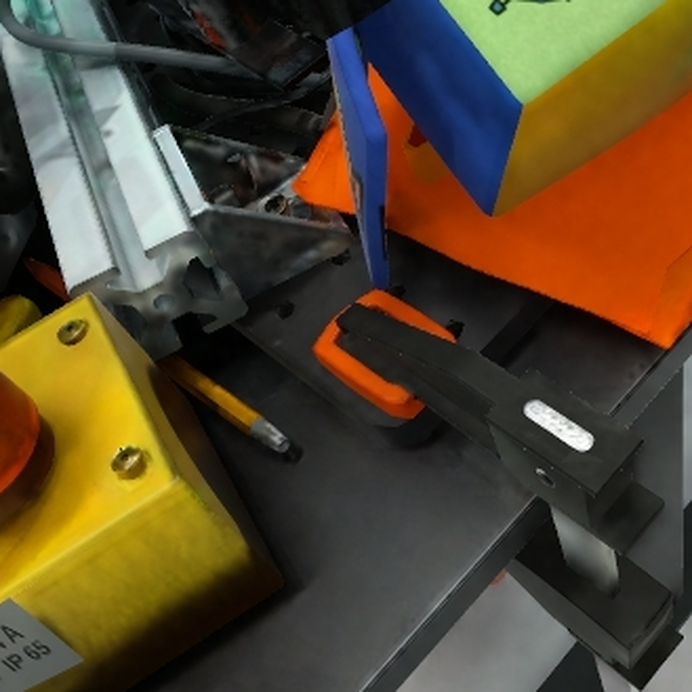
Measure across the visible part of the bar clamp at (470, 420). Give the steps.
Real span ≈ 13.2 cm
Edges: (349, 305), (672, 612)
Apparent span = sqrt((672 - 349)^2 + (612 - 305)^2) = 446 px
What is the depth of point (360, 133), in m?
0.197
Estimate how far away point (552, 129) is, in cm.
20.4
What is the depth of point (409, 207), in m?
0.263
